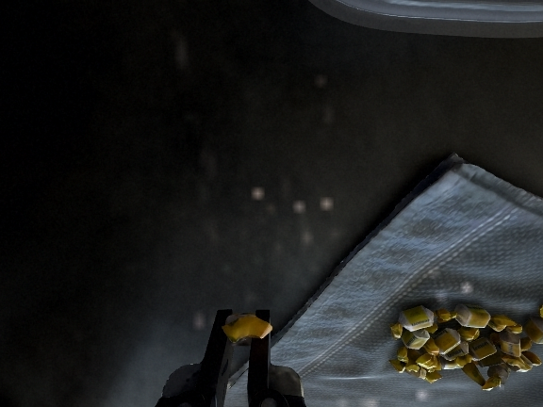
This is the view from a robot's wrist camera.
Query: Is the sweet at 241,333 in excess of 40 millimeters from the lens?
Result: yep
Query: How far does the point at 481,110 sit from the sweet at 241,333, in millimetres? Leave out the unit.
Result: 163
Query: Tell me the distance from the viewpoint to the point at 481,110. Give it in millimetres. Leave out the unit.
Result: 122
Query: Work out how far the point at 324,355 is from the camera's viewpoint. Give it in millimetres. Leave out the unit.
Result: 242
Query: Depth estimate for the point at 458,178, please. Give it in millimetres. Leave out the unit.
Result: 131
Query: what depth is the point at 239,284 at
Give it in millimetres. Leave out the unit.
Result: 196
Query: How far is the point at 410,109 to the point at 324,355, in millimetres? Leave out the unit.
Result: 244
